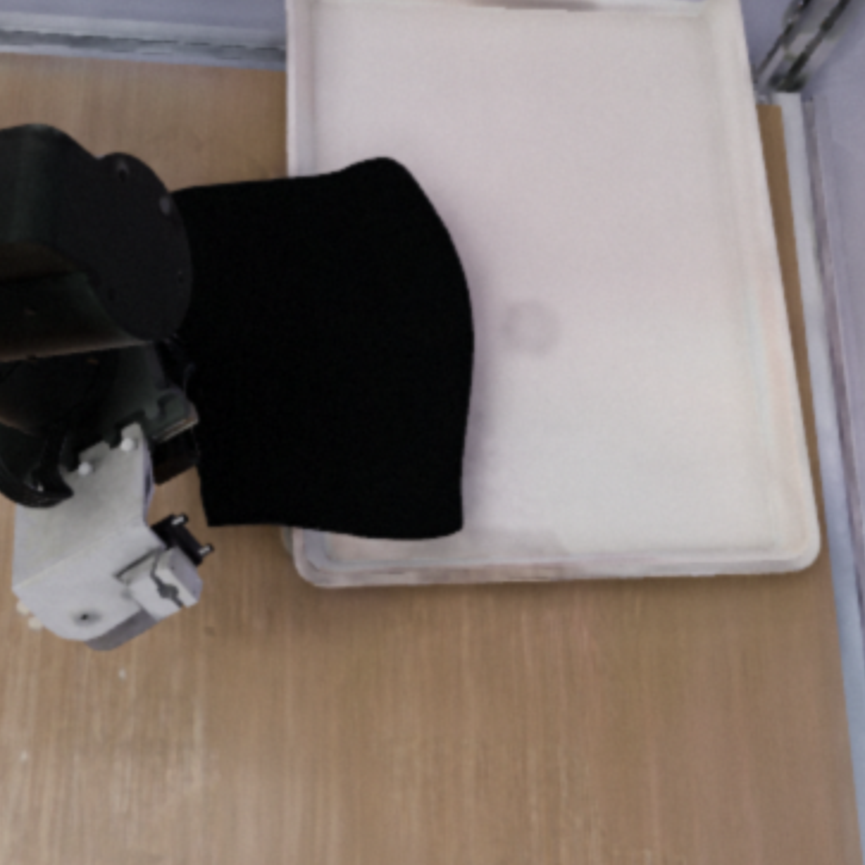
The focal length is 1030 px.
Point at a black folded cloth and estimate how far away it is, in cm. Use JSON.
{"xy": [284, 368], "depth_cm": 53.7}
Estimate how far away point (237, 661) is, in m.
0.543
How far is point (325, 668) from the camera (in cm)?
54.7
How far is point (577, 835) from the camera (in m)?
0.540
